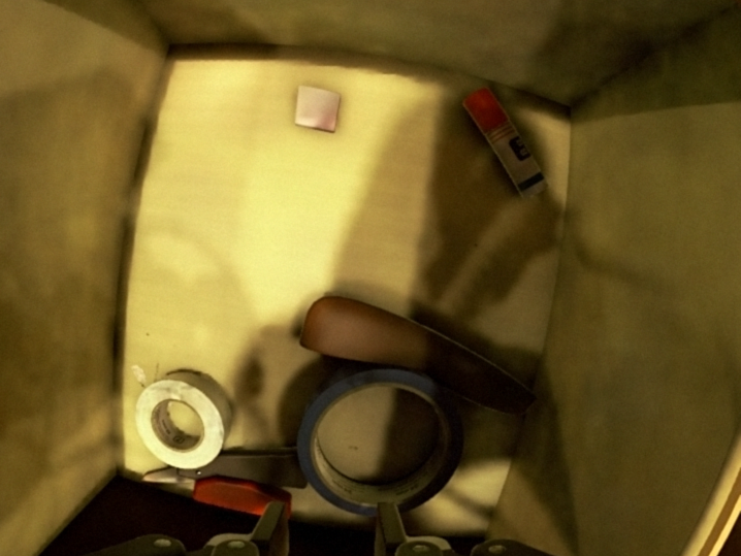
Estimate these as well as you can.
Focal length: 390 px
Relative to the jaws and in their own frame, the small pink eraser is 1.0 centimeters left, 21.1 centimeters up and 4.8 centimeters forward.
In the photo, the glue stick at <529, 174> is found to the right of the gripper.
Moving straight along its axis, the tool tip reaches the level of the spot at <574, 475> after 3.7 centimeters.
